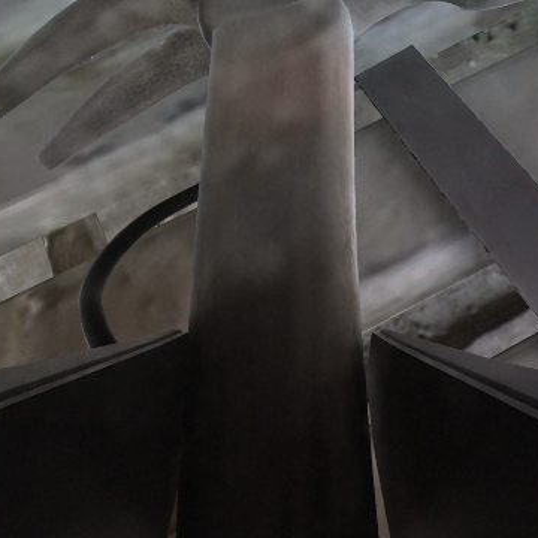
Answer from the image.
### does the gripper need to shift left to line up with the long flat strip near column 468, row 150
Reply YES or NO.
NO.

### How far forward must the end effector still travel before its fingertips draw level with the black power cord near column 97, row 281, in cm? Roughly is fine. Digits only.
5

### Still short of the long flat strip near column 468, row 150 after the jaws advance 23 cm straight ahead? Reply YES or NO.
NO.

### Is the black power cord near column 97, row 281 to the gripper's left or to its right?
left

